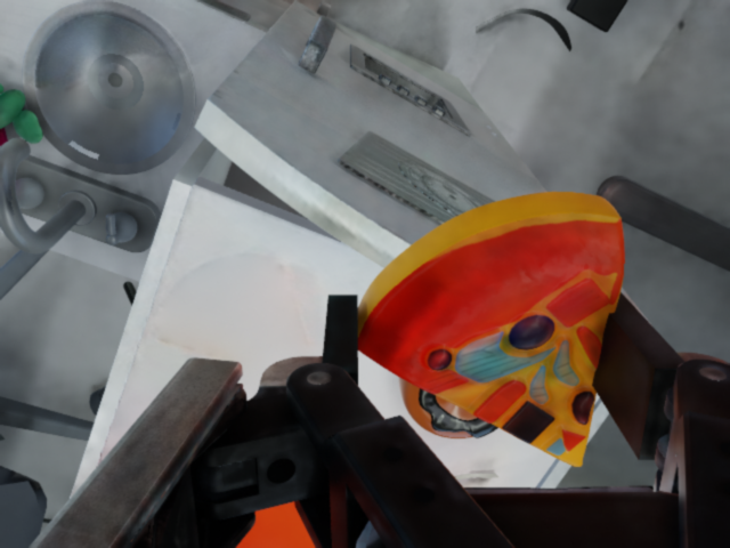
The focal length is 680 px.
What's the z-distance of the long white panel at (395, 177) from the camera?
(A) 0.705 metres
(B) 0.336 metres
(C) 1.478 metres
(B)
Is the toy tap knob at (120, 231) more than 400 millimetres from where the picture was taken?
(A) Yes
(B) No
(A)
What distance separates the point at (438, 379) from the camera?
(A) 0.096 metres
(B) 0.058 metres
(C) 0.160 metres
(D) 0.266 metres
(C)
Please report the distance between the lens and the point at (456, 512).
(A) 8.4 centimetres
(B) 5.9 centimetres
(A)
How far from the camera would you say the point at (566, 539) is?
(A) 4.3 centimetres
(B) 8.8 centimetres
(B)
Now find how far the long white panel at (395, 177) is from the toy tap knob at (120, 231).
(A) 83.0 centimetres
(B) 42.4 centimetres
(B)
